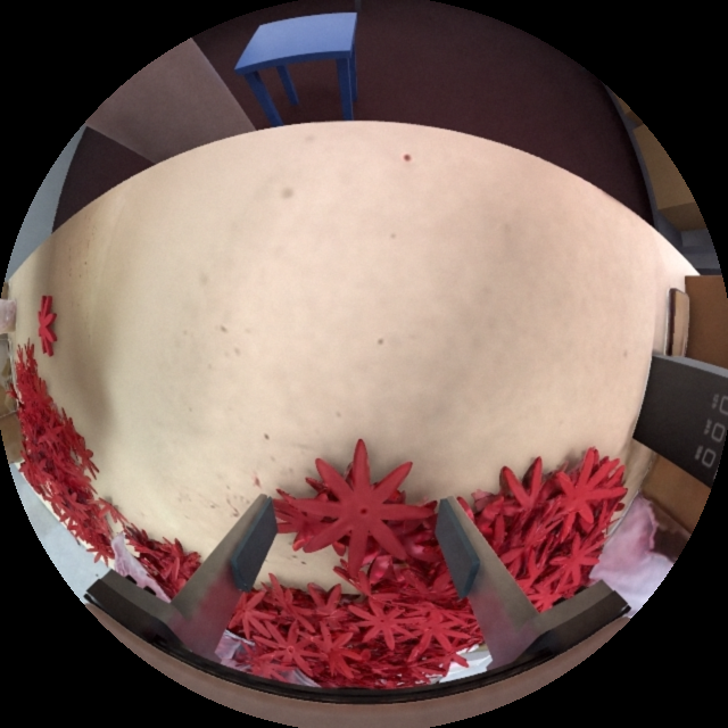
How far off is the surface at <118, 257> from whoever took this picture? ~10.3cm
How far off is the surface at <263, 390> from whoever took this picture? ~12.0cm
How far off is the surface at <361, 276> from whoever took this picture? ~10.9cm
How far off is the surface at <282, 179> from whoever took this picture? ~9.8cm
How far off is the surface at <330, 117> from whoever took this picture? ~66.9cm
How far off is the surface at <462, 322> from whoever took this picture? ~11.3cm
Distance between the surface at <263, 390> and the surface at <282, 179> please ~10.7cm
